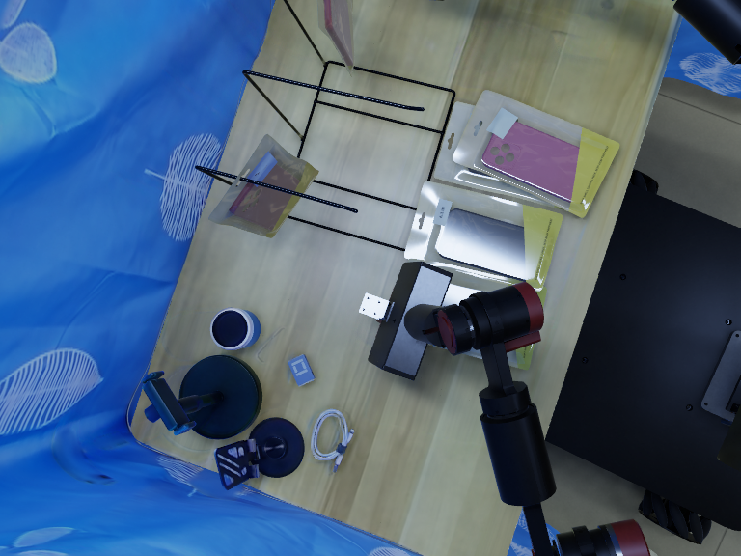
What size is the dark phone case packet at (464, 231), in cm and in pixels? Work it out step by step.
Actual span ≈ 21.0 cm
Edges: (413, 218), (552, 254)
Span in pixels = √((552 − 413)² + (254 − 218)²) = 144 px
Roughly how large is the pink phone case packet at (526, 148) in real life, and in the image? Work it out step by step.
Actual span ≈ 21.2 cm
Edges: (467, 122), (601, 181)
Span in pixels = √((601 − 467)² + (181 − 122)²) = 146 px
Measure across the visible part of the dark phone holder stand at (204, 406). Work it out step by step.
Actual span ≈ 11.5 cm
Edges: (193, 365), (213, 439)
Span in pixels = √((213 − 193)² + (439 − 365)²) = 77 px
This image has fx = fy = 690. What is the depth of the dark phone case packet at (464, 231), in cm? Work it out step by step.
Depth = focal length × actual span ÷ span in pixels = 690 × 21.0 ÷ 144 = 100.6 cm
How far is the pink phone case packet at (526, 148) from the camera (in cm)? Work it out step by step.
Depth = focal length × actual span ÷ span in pixels = 690 × 21.2 ÷ 146 = 100.2 cm
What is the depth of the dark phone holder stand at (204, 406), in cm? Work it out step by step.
Depth = focal length × actual span ÷ span in pixels = 690 × 11.5 ÷ 77 = 103.1 cm
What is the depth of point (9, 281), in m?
0.711
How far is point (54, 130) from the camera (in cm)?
67.2
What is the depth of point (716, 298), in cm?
137.3
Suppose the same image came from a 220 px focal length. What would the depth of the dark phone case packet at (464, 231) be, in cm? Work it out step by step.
Depth = focal length × actual span ÷ span in pixels = 220 × 21.0 ÷ 144 = 32.1 cm
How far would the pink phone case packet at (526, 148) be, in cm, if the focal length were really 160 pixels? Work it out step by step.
Depth = focal length × actual span ÷ span in pixels = 160 × 21.2 ÷ 146 = 23.2 cm
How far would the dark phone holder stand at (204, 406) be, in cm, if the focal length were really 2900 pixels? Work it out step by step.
Depth = focal length × actual span ÷ span in pixels = 2900 × 11.5 ÷ 77 = 433.1 cm
